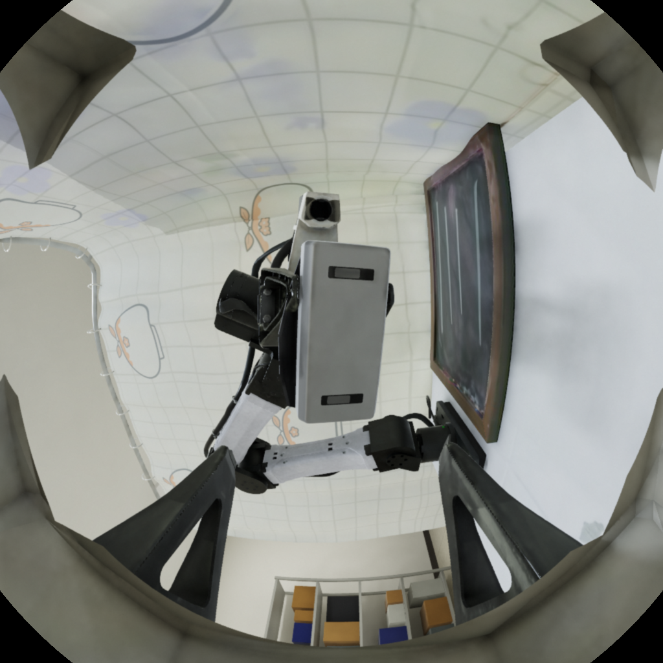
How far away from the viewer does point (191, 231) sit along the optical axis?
1.925 feet

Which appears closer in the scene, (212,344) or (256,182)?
(256,182)

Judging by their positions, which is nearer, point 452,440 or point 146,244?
point 452,440

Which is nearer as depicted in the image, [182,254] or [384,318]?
[384,318]

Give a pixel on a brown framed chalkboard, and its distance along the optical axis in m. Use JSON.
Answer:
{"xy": [483, 322], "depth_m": 0.350}

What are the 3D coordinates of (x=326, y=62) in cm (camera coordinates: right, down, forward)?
(-0.4, -22.3, 16.7)

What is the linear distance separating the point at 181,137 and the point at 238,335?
258 mm

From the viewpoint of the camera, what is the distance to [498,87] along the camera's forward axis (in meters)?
0.166

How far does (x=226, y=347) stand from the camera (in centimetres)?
63.3

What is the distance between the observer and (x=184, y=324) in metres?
0.619

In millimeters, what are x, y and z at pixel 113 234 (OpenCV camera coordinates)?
(-541, -240, 550)

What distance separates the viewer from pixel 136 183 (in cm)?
35.1

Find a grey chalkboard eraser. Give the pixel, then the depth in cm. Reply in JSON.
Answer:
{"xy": [328, 379], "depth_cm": 16.8}

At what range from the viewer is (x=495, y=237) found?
0.928 ft

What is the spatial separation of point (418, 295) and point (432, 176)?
0.846ft

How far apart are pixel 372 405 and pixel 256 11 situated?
0.910 ft

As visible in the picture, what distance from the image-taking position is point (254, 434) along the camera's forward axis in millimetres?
412

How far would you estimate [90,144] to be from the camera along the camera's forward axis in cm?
20.8

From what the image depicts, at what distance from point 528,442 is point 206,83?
1.585 ft
